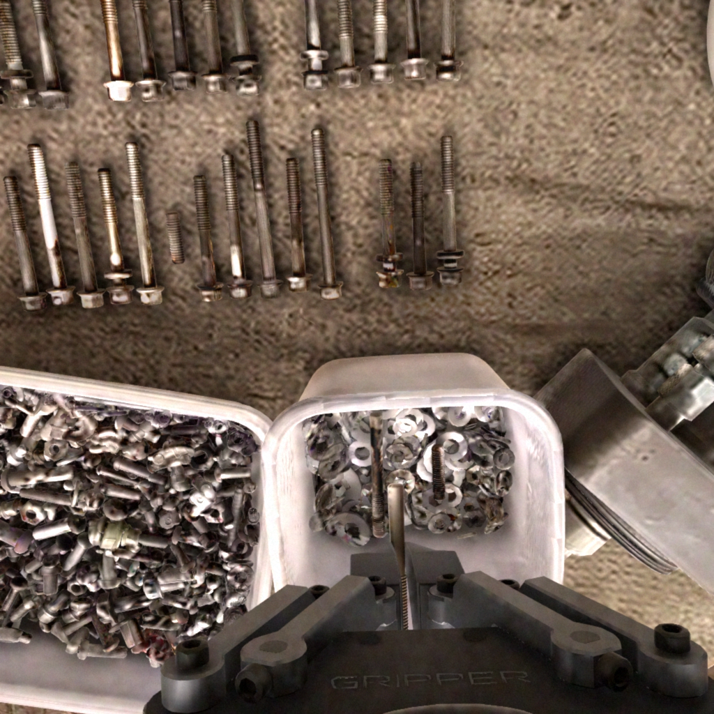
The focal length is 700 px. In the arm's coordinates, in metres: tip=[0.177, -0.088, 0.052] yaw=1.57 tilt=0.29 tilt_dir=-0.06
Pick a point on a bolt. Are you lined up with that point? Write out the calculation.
Bolt: at (217, 81)
Going straight down, the gripper lands at: (390, 459)
Gap right in the image: about -0.059 m
Gap up in the image: about 0.146 m
Image right, in the arm's axes = (cos(yaw), sin(yaw)) = (cos(1.57), sin(1.57)) = (0.001, 1.000)
Image up, in the arm's axes = (-sin(yaw), cos(yaw)) = (-1.000, 0.001)
Move = gap right * image right + gap up * image up = -0.059 * (0.001, 1.000) + 0.146 * (-1.000, 0.001) = (-0.146, -0.059) m
New position = tip + move = (0.177, -0.088) + (-0.146, -0.059) = (0.031, -0.147) m
Length of the move = sqrt((-0.146)^2 + (-0.059)^2) = 0.157 m
Lined up (within 0.02 m)? 0.157 >= 0.02, so no
